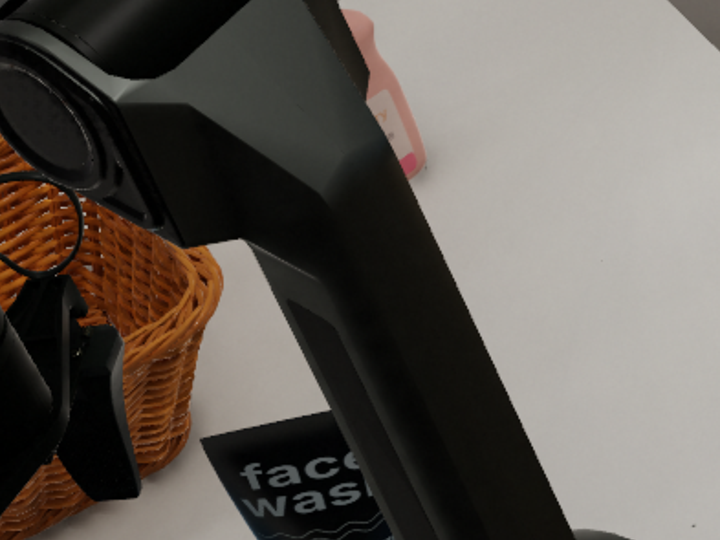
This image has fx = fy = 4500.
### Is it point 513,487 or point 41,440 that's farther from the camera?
point 41,440

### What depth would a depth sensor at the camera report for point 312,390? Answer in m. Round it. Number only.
1.9

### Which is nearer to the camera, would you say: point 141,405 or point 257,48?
point 257,48

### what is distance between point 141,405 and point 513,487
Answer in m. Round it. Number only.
0.5

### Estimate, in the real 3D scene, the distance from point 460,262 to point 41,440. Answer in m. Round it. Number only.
0.4

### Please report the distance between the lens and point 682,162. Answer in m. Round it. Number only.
2.0

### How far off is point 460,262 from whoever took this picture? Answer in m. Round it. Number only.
2.0

